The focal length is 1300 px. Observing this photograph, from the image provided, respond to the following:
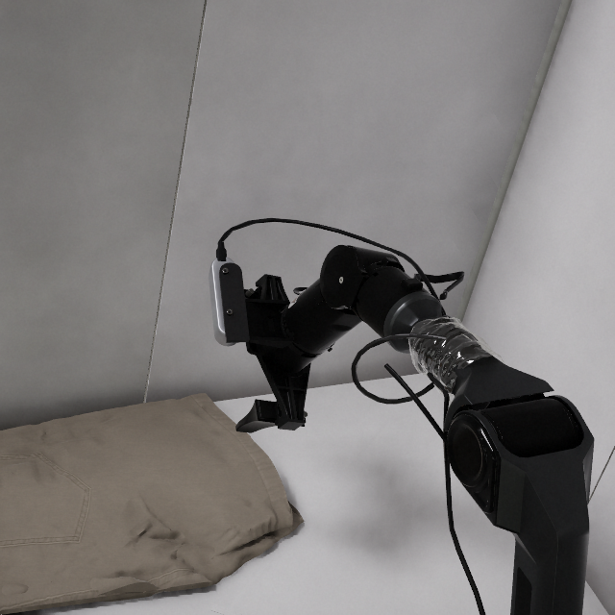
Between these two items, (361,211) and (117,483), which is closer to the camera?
(117,483)

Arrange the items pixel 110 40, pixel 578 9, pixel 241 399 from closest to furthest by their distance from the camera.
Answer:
pixel 110 40, pixel 578 9, pixel 241 399

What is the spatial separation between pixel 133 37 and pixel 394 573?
634 mm

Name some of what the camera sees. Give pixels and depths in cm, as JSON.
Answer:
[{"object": "khaki garment", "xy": [126, 518], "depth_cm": 136.7}]

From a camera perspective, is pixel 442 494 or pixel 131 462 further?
pixel 442 494

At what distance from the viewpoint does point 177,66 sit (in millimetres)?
1286

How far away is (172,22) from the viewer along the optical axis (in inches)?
49.31

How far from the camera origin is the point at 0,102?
1.230 m

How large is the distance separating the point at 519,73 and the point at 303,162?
0.280 metres

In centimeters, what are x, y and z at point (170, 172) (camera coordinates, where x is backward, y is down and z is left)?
(-136.4, -14.2, 14.4)

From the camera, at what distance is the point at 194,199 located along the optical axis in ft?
4.597

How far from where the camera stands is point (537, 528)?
0.960 metres

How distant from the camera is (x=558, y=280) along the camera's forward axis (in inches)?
60.09

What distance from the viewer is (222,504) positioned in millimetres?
1407

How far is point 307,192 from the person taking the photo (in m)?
1.468

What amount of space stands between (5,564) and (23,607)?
50 millimetres

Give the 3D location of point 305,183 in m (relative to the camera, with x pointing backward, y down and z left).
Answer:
(-1.457, -0.140, 0.003)

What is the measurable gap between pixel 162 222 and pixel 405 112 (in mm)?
301
